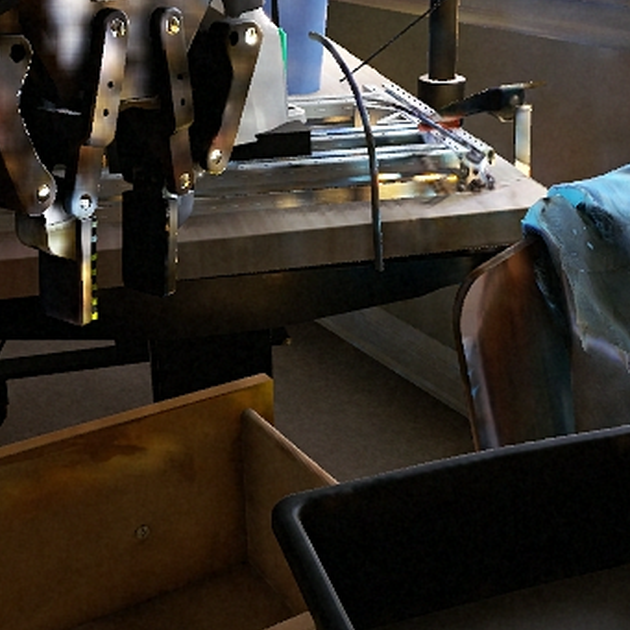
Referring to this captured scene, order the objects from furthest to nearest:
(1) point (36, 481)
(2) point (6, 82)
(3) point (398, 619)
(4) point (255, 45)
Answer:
1. (1) point (36, 481)
2. (4) point (255, 45)
3. (3) point (398, 619)
4. (2) point (6, 82)

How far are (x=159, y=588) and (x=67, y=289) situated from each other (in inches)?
12.66

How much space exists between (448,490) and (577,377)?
0.245 meters

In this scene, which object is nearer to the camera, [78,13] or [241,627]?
[78,13]

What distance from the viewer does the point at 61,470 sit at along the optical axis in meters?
0.582

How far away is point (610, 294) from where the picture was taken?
2.001 ft

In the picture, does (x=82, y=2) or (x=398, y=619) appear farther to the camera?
(x=398, y=619)

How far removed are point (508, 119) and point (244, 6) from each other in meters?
0.288

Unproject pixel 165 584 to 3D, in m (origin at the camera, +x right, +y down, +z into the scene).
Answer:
(-0.088, 0.159, 0.643)

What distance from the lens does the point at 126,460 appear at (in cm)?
60.1

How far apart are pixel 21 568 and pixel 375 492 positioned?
0.298 meters

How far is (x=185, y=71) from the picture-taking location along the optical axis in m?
0.370

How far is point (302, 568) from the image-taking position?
0.323 metres

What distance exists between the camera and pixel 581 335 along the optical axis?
591 millimetres

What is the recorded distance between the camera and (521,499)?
1.259 feet

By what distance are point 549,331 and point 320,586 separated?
35.8 cm

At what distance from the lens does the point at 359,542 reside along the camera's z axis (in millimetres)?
365

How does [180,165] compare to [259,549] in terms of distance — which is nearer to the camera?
[180,165]

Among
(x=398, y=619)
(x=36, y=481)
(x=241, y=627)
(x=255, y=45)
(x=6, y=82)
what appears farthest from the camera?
(x=241, y=627)

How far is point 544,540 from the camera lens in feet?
1.280

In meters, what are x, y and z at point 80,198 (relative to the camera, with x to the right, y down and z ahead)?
(-0.076, -0.038, 0.350)

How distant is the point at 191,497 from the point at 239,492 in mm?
32

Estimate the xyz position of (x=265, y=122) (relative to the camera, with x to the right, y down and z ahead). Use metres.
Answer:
(-0.042, -0.163, 0.904)
